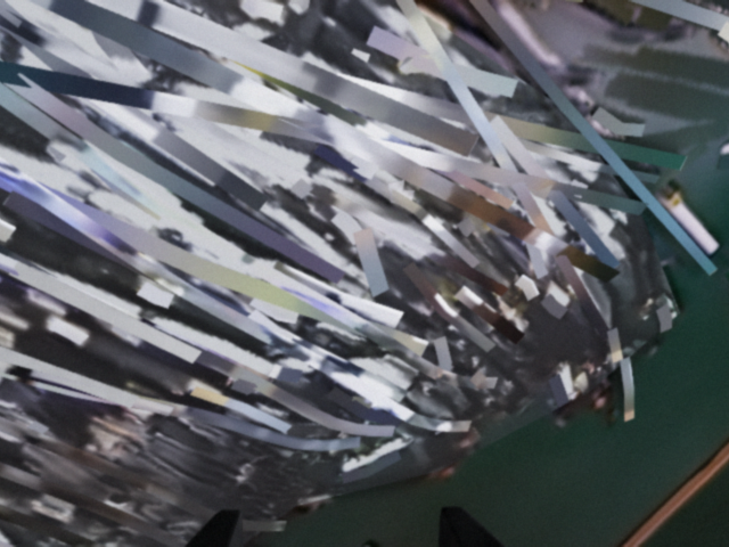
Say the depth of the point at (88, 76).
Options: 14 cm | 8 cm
14 cm
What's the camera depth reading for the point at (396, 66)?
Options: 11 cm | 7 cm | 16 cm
16 cm
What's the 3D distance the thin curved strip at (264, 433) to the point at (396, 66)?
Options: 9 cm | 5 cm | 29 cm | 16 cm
9 cm
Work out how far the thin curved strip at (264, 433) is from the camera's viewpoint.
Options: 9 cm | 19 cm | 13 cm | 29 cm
19 cm
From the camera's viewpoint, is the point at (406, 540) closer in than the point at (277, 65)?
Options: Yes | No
No
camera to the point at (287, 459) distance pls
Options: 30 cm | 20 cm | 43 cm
20 cm
